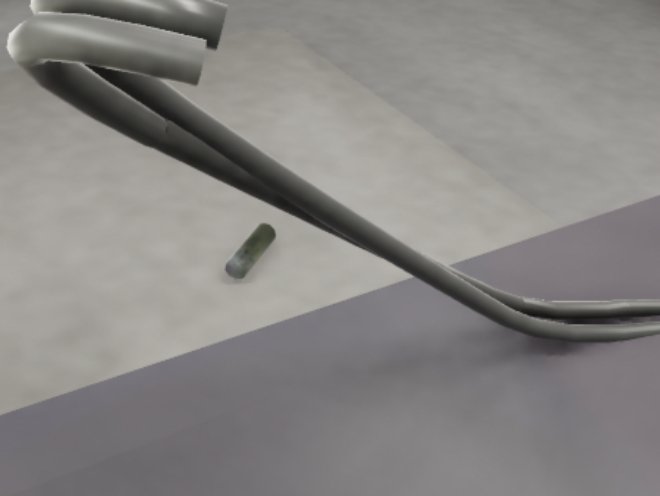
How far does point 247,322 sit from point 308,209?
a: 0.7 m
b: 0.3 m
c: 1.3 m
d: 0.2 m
c
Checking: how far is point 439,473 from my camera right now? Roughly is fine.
0.2 m
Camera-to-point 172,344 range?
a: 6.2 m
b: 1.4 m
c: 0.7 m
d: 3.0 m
b
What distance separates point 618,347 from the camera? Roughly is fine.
0.3 m
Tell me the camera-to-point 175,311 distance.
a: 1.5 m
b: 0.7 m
a
